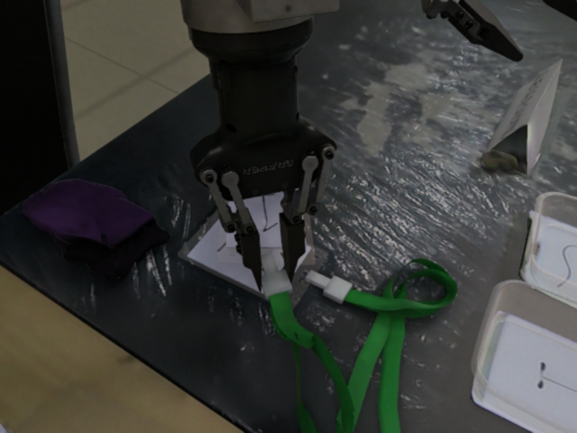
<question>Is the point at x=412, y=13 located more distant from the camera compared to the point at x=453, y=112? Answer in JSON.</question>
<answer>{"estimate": true}</answer>
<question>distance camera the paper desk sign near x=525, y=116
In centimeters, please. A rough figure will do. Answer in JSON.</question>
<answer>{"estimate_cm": 61}</answer>
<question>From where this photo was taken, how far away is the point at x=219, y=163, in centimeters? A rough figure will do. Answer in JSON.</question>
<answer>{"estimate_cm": 34}</answer>
